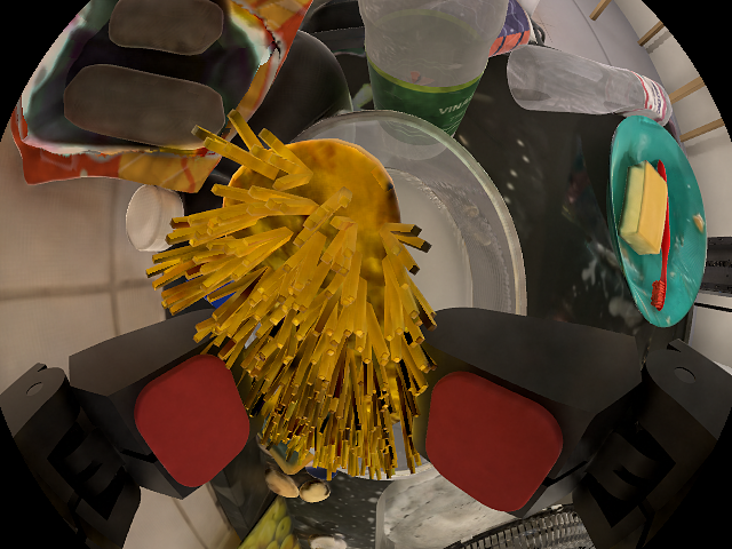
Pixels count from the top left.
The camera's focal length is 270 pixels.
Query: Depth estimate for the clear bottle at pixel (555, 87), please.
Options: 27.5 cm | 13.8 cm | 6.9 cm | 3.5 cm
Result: 13.8 cm
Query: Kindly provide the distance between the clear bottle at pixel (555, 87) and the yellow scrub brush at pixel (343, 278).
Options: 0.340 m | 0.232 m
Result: 0.232 m
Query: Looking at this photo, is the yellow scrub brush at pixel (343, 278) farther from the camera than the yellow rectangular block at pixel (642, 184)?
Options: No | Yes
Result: No
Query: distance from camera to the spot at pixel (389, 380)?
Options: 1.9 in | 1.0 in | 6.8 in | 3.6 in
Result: 3.6 in
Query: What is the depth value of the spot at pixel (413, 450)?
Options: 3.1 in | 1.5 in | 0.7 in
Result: 3.1 in
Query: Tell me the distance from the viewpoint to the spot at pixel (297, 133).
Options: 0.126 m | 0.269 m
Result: 0.126 m
